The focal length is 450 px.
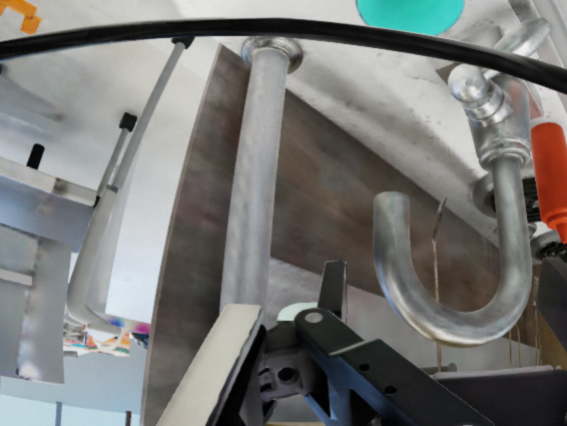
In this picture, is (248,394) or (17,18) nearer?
(248,394)

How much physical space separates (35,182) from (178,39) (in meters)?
0.463

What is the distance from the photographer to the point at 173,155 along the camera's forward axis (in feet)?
5.164

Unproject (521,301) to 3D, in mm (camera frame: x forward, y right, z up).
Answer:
(213, 128, -48)

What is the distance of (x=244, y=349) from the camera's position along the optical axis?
9.9 cm

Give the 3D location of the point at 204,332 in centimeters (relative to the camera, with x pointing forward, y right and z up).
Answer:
(23.8, -4.5, -6.5)

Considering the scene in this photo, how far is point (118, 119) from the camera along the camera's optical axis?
1.384m

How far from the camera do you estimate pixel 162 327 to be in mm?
221

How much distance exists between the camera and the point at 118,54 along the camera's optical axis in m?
1.100

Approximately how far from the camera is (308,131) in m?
0.345

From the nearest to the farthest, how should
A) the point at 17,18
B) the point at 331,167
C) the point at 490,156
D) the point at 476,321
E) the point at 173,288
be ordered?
the point at 476,321, the point at 173,288, the point at 490,156, the point at 331,167, the point at 17,18

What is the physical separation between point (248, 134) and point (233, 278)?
8.6 cm

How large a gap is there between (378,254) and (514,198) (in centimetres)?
9.7

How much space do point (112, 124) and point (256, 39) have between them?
1.269 m

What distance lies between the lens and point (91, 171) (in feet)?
5.693

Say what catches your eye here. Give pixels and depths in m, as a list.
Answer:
- faucet [391,250]: 0.211 m
- tap lever [466,82]: 0.236 m
- red squeeze bottle [556,188]: 0.298 m

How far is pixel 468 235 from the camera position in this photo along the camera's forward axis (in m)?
0.530

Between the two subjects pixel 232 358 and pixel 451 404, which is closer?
pixel 451 404
